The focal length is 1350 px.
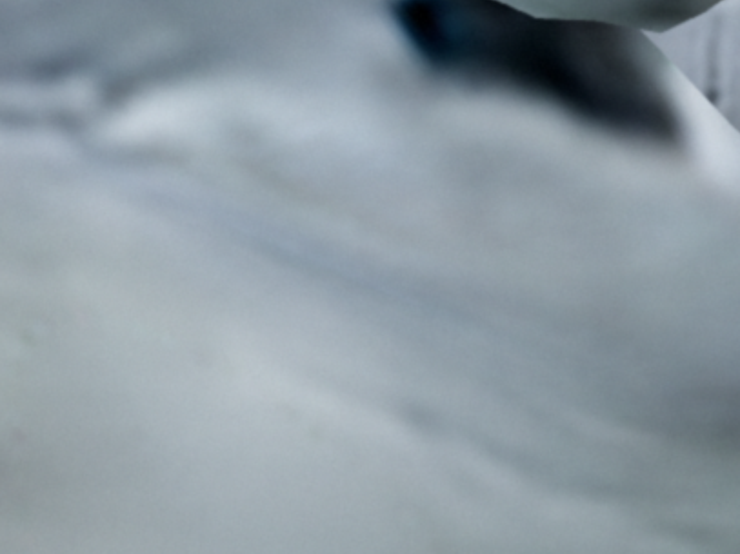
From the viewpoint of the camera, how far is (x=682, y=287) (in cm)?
7.6

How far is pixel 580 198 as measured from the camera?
7.5cm

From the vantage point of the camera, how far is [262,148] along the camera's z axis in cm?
7.5

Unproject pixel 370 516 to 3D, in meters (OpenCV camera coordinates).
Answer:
(0.000, 0.016, 0.093)

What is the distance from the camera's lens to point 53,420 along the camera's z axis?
0.291ft

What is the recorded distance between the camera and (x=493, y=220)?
0.246ft

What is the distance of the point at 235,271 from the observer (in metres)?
0.082

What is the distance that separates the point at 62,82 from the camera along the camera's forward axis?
75 mm

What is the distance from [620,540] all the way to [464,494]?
11 mm

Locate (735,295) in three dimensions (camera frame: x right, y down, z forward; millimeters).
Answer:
(20, 1, 76)

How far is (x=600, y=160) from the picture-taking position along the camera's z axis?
0.245ft

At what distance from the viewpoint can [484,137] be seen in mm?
75

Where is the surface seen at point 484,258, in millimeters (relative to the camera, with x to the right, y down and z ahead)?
(6, -1, 75)
